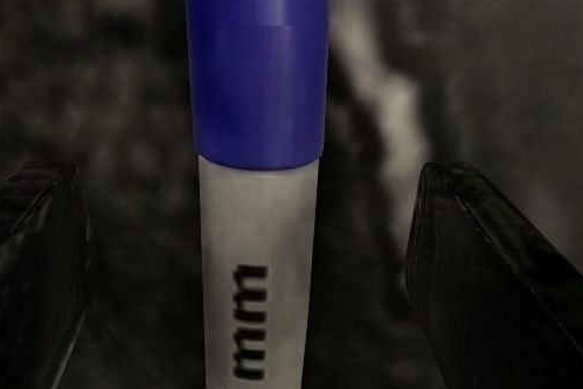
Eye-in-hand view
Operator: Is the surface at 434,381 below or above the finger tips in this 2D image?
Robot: Below.
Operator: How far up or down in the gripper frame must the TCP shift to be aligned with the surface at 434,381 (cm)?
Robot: 4.5 centimeters down.
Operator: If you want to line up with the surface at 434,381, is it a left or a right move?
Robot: Right.
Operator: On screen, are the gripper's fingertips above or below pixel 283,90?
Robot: Below.
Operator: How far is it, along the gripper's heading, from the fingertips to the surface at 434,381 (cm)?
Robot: 0.6 centimeters.
